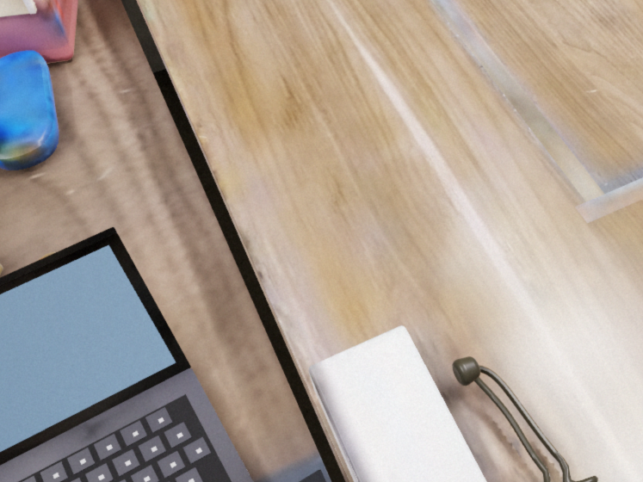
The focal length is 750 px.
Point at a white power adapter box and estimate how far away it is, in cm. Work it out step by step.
Location: (414, 478)
Edge pixels: (351, 476), (456, 423)
Apparent span = √((456 - 351)² + (476 - 423)²) = 118 px
Physical span ≈ 7.2 cm
Distance = focal length × physical span / apparent span = 750 × 7.2 / 118 = 45.8 cm
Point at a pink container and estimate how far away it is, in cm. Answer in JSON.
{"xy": [5, 36], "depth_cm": 78.3}
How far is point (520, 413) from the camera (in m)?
0.506
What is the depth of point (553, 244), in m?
0.590
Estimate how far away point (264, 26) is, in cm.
72.6
